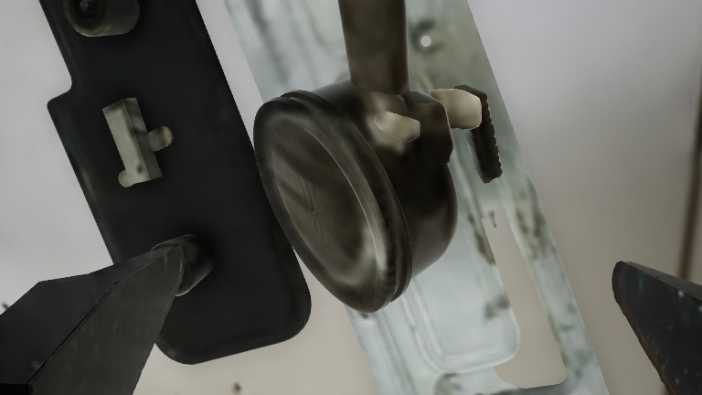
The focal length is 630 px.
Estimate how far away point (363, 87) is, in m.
0.18
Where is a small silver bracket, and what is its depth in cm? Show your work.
Position in the image: (129, 144)
Edge pixels: (132, 98), (151, 180)
Size in the image = √((151 − 132)² + (180 − 98)²) = 84 px
Real size ≈ 3.2 cm
Depth = focal length × real size / size in the image = 630 × 3.2 / 84 = 24.0 cm
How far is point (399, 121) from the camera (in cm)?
16.8
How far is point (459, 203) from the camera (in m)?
0.22
